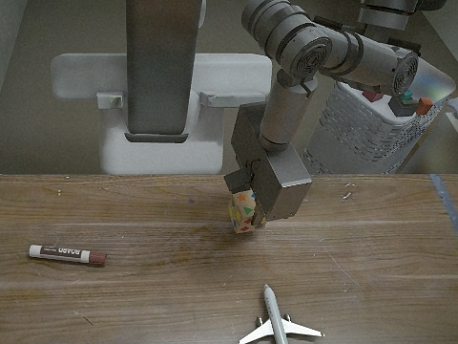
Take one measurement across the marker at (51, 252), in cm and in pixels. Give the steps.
Physical size ~ 9.5 cm
Edge pixels: (29, 250), (88, 257)
Apparent size = sqrt((88 - 29)**2 + (257 - 250)**2) = 59 px
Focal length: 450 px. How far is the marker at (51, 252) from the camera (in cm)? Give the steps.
Depth = focal length * physical size / apparent size = 450 * 9.5 / 59 = 72.5 cm
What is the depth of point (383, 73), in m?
0.633
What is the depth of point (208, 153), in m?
1.131
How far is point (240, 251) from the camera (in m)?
0.759
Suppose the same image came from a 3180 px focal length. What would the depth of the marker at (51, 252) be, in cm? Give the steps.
Depth = focal length * physical size / apparent size = 3180 * 9.5 / 59 = 512.0 cm
